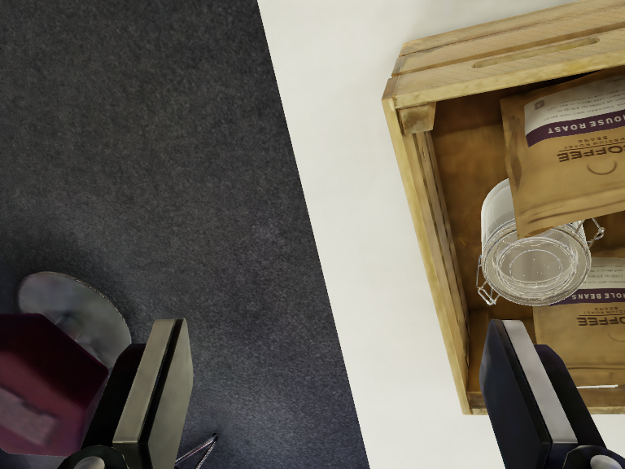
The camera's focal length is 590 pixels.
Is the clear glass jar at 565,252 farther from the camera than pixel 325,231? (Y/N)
N.
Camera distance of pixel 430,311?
Around 72.2 cm.
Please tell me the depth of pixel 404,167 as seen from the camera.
46.4 cm.
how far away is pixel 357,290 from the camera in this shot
Around 72.9 cm.
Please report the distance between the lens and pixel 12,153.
Pixel 12,153 sits about 169.2 cm away.
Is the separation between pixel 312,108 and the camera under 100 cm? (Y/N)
Y.
